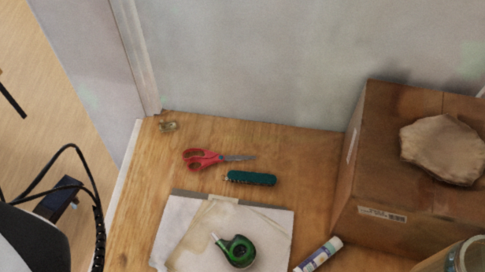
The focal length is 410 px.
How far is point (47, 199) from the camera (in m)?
1.382
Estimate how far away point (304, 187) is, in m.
0.747
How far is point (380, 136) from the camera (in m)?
0.594
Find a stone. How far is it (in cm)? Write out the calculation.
Position in the image: (429, 151)
Edge pixels: (405, 126), (484, 168)
Span in the image = sqrt((484 - 405)^2 + (168 - 126)^2) = 89 px
Actual span: about 11.7 cm
Depth = focal length * actual span / span in the image = 410 * 11.7 / 89 = 53.9 cm
